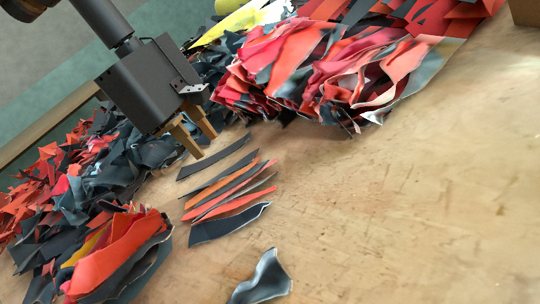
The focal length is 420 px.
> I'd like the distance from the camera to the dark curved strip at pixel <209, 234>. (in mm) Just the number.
602
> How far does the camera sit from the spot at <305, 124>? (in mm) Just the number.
721
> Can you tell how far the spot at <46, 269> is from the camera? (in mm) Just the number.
811
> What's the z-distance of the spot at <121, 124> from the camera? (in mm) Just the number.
1193
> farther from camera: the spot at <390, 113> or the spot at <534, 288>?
spot at <390, 113>
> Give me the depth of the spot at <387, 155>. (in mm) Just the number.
533
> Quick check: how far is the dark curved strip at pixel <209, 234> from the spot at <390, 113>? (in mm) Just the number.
316
